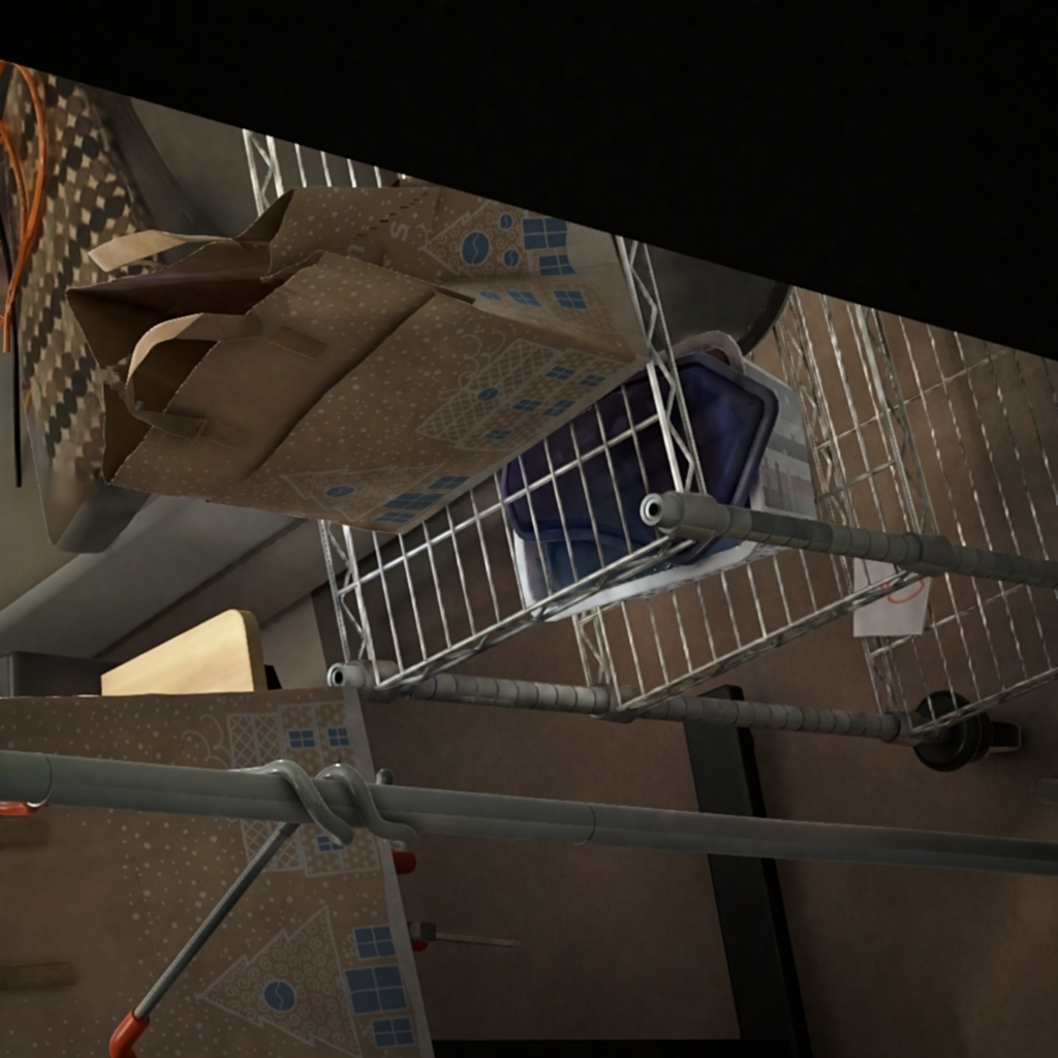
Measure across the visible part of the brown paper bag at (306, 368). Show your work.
Actual size ≈ 42.0 cm
Edges: (105, 411), (632, 301)
Apparent size = √((632 - 105)² + (411 - 301)²) = 538 px
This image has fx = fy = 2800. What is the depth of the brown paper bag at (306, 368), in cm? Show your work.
Distance from the camera = focal length × actual size / apparent size = 2800 × 42.0 / 538 = 218.6 cm
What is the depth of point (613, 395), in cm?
244.7
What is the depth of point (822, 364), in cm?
334.3
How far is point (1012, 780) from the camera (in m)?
3.08
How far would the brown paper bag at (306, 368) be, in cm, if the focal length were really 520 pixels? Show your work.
Distance from the camera = focal length × actual size / apparent size = 520 × 42.0 / 538 = 40.6 cm
